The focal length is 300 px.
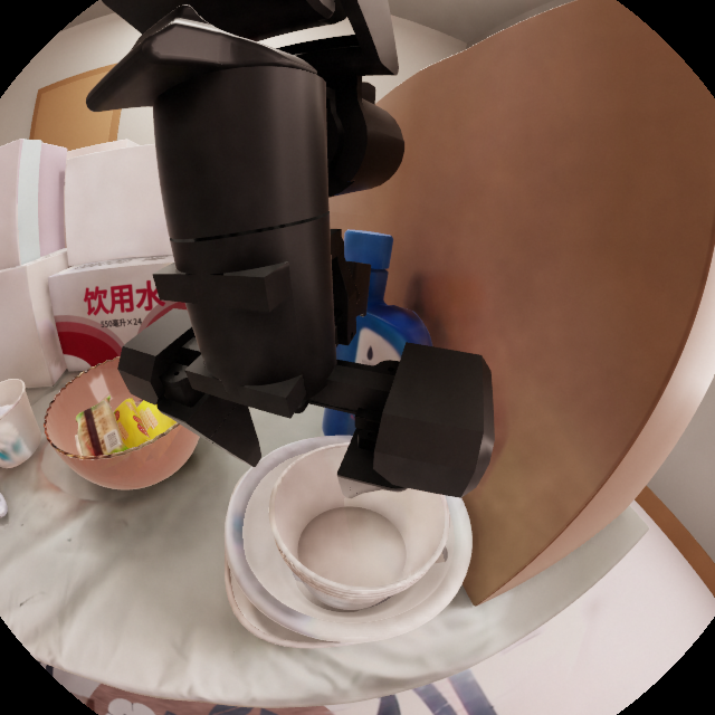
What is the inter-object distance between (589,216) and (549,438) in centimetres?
13.1

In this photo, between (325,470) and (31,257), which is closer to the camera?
(325,470)

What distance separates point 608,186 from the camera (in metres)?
0.101

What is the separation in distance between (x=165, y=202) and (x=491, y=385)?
0.131m

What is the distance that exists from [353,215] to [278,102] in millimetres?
487

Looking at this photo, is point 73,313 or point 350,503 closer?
point 350,503

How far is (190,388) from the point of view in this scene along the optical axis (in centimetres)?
13.7

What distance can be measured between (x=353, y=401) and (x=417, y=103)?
1.144 feet

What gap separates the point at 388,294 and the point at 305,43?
1.013ft

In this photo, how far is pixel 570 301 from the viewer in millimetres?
140

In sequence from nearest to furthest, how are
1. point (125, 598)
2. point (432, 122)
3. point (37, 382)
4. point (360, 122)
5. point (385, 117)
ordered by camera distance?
point (360, 122)
point (385, 117)
point (125, 598)
point (432, 122)
point (37, 382)

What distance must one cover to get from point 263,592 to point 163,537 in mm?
143

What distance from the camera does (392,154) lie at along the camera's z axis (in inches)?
5.19

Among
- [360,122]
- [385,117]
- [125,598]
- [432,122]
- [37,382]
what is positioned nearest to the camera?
[360,122]

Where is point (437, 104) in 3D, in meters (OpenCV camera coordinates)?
(0.083, -0.265, 0.233)

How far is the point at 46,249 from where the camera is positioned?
32.4cm

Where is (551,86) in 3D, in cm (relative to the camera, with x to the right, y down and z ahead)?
(12.6, -17.6, 11.2)

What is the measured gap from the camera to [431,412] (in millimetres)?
96

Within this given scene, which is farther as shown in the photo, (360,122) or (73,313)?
(73,313)

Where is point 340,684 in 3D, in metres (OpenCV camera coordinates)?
(-0.013, 0.241, 0.131)

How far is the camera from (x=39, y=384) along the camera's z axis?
33.4 centimetres

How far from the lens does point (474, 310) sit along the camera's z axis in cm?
22.8

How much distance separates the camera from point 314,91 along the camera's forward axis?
6.1 centimetres
